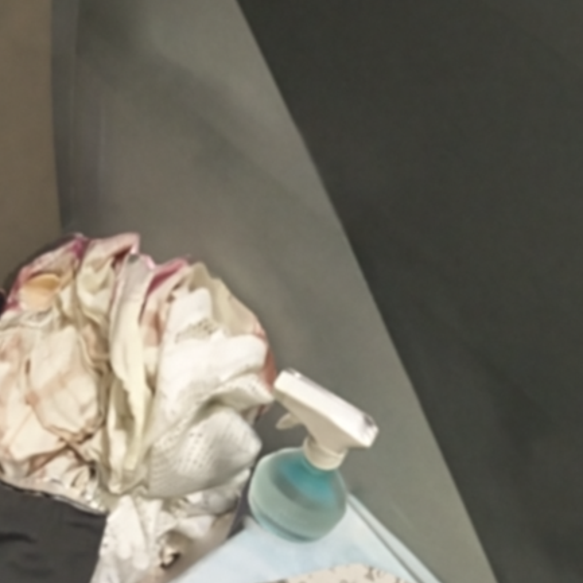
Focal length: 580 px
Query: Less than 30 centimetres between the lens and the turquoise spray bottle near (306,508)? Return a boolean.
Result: False
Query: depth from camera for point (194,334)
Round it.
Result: 56 centimetres
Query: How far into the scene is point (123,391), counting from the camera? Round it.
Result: 56 centimetres
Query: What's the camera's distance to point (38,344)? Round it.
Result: 66 centimetres
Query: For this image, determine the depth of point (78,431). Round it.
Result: 61 centimetres
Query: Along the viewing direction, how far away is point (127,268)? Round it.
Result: 59 centimetres
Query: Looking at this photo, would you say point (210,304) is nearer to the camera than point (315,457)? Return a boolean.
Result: False
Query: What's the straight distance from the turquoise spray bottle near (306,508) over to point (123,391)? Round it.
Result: 22 centimetres
